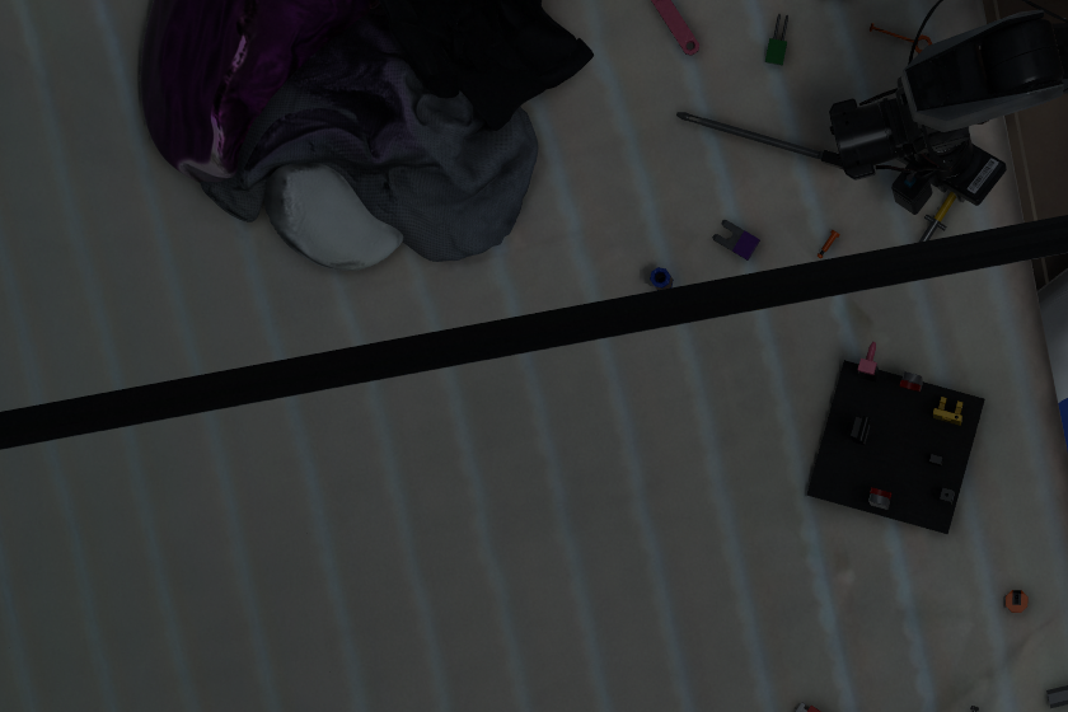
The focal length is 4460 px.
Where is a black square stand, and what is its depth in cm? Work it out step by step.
Location: (909, 425)
Opposite edges: (829, 415), (970, 454)
Span in the image = sqrt((970 - 829)^2 + (454 - 415)^2) = 146 px
Physical span ≈ 14.4 cm
Depth = focal length * physical span / span in the image = 4460 * 14.4 / 146 = 439.9 cm
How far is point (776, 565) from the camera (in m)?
4.405
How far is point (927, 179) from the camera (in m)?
4.299
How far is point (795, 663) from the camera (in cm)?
439.3
